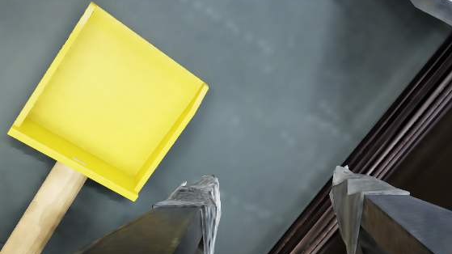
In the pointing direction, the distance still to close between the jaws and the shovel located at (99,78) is 103 millimeters.
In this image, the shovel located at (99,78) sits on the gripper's left.
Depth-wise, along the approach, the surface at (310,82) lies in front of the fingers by 124 millimeters.
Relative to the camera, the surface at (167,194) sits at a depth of 279 millimeters.
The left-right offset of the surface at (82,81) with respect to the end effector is 87 millimeters left.
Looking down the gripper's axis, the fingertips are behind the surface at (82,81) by 101 millimeters.
